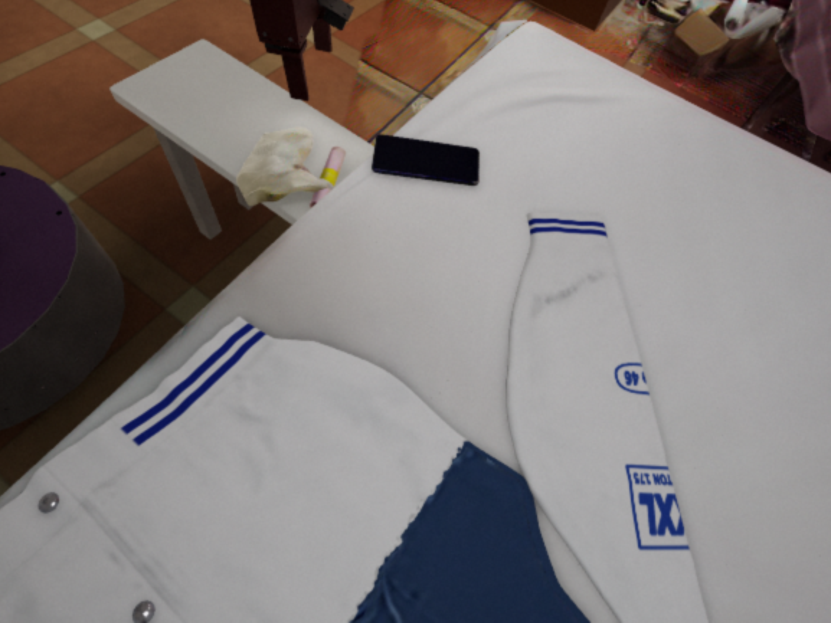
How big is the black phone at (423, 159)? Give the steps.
Real span: about 15.8 cm
Opposite edges: (373, 152), (479, 167)
Apparent span = sqrt((479 - 373)^2 + (167 - 152)^2) = 107 px
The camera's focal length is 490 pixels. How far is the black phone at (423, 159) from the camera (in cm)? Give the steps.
Depth = focal length * real span / apparent span = 490 * 15.8 / 107 = 72.4 cm
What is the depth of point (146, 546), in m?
0.423
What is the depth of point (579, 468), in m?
0.514
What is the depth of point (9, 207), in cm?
105.2
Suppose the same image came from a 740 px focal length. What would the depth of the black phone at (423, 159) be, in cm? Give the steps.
Depth = focal length * real span / apparent span = 740 * 15.8 / 107 = 109.3 cm
